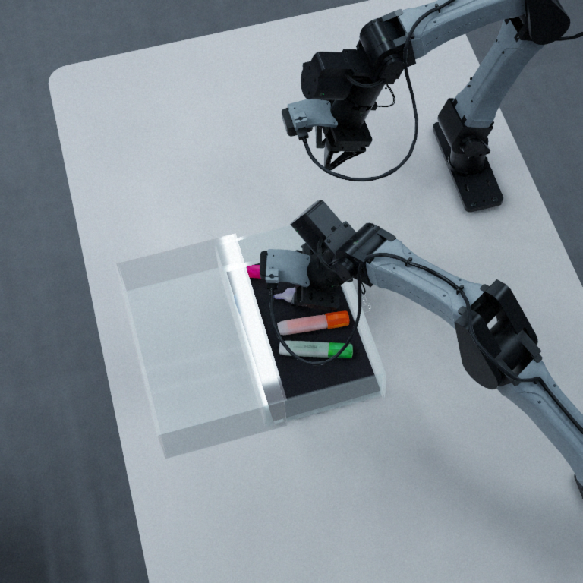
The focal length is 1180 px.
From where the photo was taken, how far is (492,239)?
202.1 centimetres

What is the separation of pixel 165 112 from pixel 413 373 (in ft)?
2.310

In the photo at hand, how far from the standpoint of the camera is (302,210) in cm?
206.9

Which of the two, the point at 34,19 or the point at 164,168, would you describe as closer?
the point at 164,168

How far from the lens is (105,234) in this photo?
6.759ft

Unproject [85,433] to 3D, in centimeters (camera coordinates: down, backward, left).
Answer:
(32.5, -269.5, 47.3)

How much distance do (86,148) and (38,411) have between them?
812mm

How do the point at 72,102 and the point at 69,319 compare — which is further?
the point at 69,319

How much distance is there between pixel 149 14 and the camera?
336.8 centimetres

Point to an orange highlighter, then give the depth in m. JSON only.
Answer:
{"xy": [289, 326], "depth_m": 1.922}

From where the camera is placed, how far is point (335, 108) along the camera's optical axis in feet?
6.070

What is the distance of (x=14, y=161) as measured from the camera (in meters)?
3.112

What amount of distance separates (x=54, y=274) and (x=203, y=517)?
4.222 feet

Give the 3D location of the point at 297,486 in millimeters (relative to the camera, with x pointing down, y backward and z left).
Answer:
(299, -1802, -10)

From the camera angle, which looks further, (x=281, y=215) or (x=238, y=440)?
(x=281, y=215)

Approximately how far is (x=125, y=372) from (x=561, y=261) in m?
0.754

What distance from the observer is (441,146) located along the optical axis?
2109mm

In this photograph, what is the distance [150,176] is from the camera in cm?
212.1
